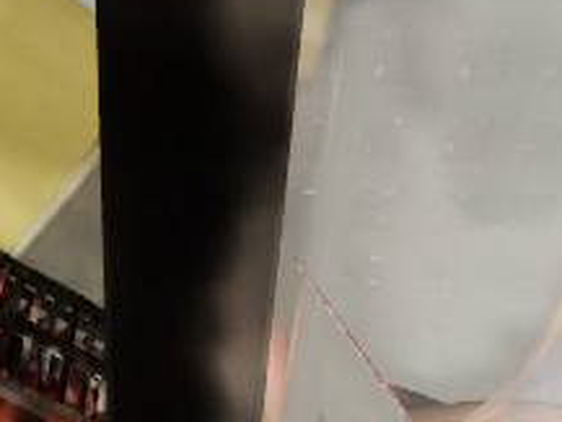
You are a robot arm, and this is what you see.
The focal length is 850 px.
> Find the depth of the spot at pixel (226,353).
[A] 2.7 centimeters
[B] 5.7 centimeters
[B] 5.7 centimeters
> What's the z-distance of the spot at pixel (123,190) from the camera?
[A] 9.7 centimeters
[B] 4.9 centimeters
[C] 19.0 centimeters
[B] 4.9 centimeters
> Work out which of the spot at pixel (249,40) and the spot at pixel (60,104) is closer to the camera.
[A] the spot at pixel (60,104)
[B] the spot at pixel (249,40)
[B] the spot at pixel (249,40)
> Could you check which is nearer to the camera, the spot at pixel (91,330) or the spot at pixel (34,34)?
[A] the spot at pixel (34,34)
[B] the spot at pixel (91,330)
[A] the spot at pixel (34,34)
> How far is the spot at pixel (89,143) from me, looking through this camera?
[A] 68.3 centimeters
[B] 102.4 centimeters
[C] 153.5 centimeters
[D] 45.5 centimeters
[D] 45.5 centimeters
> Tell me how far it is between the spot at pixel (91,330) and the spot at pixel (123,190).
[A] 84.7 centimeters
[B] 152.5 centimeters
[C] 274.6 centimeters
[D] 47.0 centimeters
[D] 47.0 centimeters
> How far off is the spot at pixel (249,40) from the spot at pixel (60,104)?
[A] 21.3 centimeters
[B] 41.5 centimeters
[B] 41.5 centimeters
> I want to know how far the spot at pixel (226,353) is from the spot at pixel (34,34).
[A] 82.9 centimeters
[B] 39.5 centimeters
[B] 39.5 centimeters
